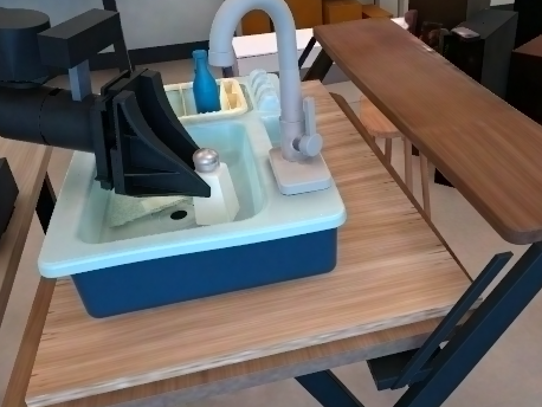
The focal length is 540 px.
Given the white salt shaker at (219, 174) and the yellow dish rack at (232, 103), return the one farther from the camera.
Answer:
yellow dish rack
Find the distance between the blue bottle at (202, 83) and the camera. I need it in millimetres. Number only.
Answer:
680
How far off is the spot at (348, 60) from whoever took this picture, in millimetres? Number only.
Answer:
802
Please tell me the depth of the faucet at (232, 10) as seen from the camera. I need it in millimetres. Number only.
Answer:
431
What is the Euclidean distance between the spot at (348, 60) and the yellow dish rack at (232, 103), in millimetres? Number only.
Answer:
195
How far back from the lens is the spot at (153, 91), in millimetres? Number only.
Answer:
526
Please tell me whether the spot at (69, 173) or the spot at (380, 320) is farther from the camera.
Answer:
spot at (69, 173)
